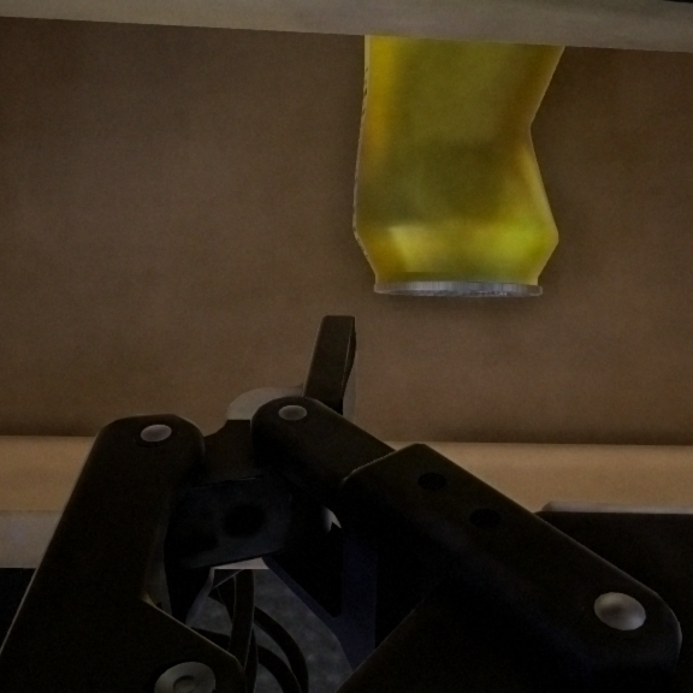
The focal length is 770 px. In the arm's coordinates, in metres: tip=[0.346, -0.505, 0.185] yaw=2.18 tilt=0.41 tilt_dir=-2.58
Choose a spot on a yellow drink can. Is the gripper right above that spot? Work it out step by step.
Yellow drink can: pixel (491, 212)
Spot straight below the gripper: (485, 330)
Gap right in the picture ≈ -0.009 m
Gap up in the picture ≈ 0.034 m
Picture right, in the arm's axes = (cos(yaw), sin(yaw)) = (cos(2.18), sin(2.18)) = (-0.572, 0.820)
Picture up, in the arm's axes = (-sin(yaw), cos(yaw)) = (-0.820, -0.572)
Move = gap right * picture right + gap up * picture up = -0.009 * (-0.572, 0.820) + 0.034 * (-0.820, -0.572) = (-0.023, -0.027) m
New position = tip + move = (0.346, -0.505) + (-0.023, -0.027) = (0.323, -0.532) m
Length of the move = sqrt((-0.023)^2 + (-0.027)^2) = 0.035 m
Lined up (within 0.02 m)? 0.035 >= 0.02, so no
